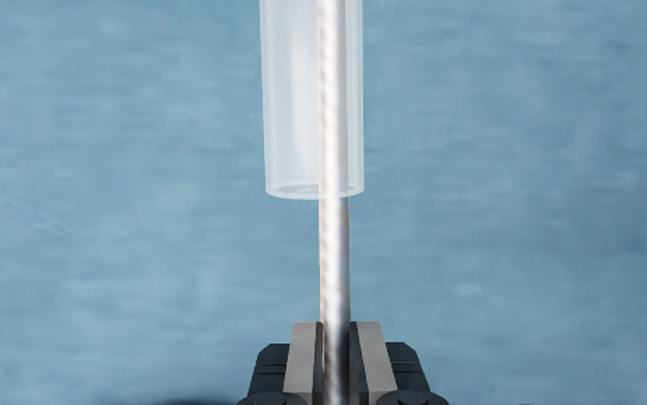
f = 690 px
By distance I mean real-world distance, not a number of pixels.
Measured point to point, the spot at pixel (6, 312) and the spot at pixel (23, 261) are 0.9in apart.
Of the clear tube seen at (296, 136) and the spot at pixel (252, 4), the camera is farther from the spot at pixel (252, 4).
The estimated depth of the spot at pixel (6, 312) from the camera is 11.1in.
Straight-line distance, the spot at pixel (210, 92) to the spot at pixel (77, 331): 4.4in.
